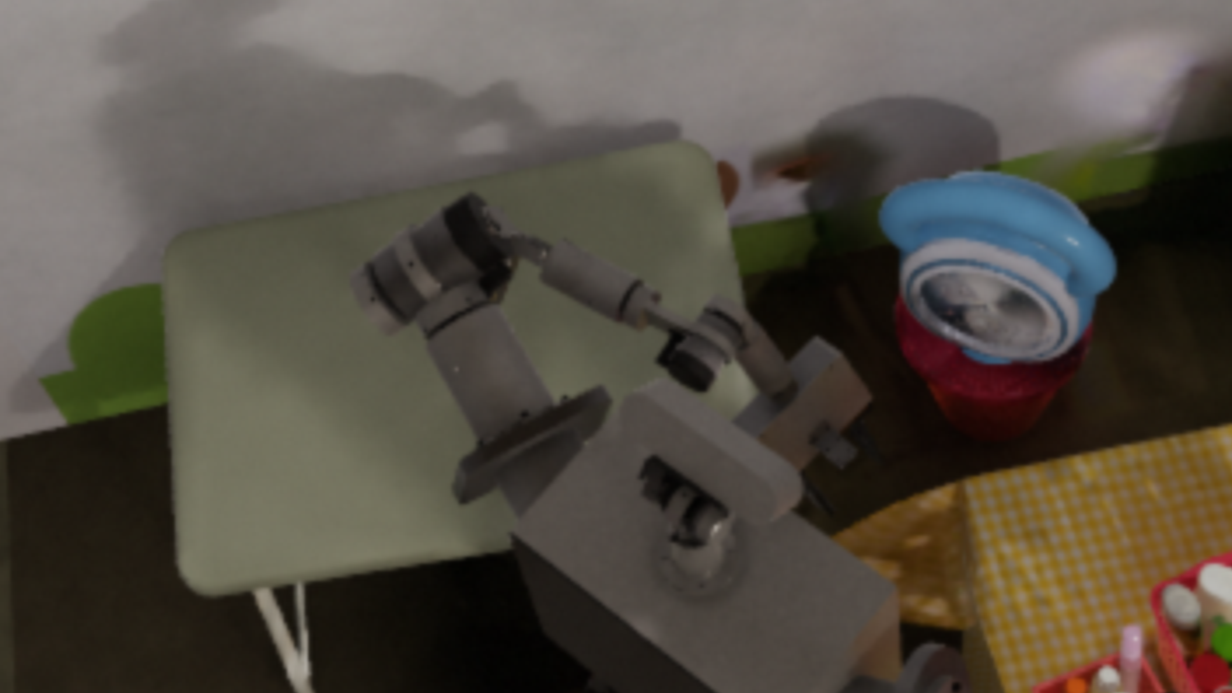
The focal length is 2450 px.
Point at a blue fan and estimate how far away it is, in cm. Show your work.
Position in the image: (1027, 299)
Opposite edges: (882, 204), (1091, 316)
Size in the image = √((1091 - 882)² + (316 - 204)²) = 237 px
Physical size ≈ 29.8 cm
Depth = focal length × physical size / size in the image = 2450 × 29.8 / 237 = 308.1 cm
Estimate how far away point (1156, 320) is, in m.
3.45
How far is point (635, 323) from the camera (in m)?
2.56
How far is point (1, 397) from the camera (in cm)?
365.4
